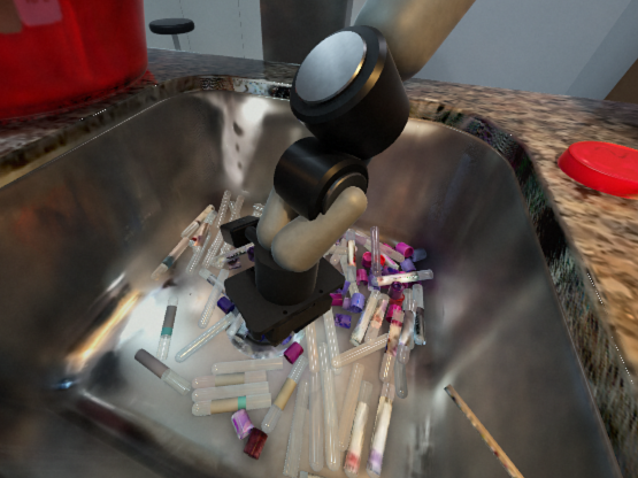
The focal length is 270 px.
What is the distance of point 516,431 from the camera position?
16.7 centimetres

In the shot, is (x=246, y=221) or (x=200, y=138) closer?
(x=246, y=221)

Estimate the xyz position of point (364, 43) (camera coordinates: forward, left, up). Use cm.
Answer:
(14.1, -2.2, 10.6)

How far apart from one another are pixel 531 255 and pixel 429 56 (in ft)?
0.472

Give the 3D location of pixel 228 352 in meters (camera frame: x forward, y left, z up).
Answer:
(0.308, 0.112, -0.130)

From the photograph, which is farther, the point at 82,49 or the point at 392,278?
the point at 392,278

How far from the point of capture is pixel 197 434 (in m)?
0.250

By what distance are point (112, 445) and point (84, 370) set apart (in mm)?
99

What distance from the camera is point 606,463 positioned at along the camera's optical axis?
12.1 cm

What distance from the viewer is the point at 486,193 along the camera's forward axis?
0.282 m

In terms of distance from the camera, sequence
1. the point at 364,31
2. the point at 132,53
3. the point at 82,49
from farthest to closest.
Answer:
the point at 132,53 > the point at 82,49 > the point at 364,31

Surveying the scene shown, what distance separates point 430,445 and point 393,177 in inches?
11.24

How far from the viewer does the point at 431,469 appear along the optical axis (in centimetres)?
24.4

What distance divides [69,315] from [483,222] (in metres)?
0.440

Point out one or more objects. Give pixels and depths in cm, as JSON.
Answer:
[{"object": "thin tan rod", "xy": [459, 401], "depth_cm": 6.3}, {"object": "clear tube", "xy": [220, 390], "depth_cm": 26.9}, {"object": "loose sample tube", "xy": [413, 277], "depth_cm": 36.2}]

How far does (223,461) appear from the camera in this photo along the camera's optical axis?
0.792ft

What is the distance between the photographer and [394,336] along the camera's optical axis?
31.4 centimetres

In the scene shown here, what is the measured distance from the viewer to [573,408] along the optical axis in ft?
0.456
